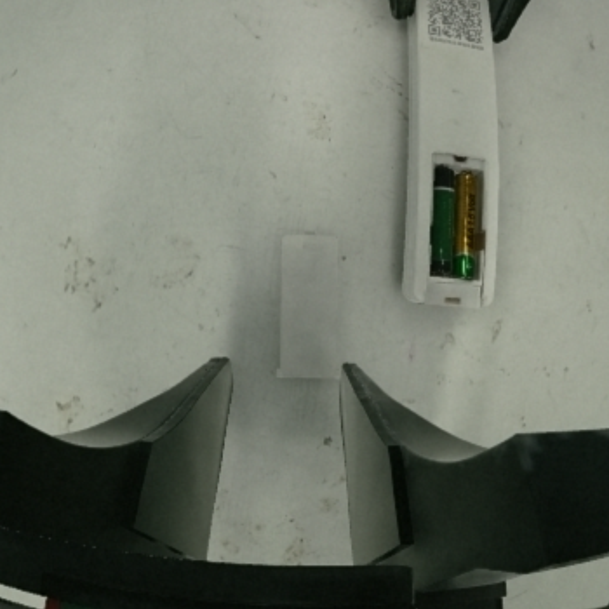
Prompt: Any idea how far the white remote control at x=458, y=120 is from the battery cover at x=314, y=254?
Response: 8.3 cm

Prompt: What is the true 3D distance from the green battery at x=437, y=253 to the spot at pixel x=479, y=465?
Response: Approximately 13.5 cm.

Prompt: For this image, determine the depth of the green battery at x=437, y=253.
Response: Roughly 16.8 cm from the viewpoint.

Prompt: What distance separates the battery cover at x=314, y=254 from the camera?
Response: The depth is 18.4 cm.

Prompt: How far off is the white remote control at x=458, y=120 from whoever took this picture?
Response: Depth: 16.1 cm.

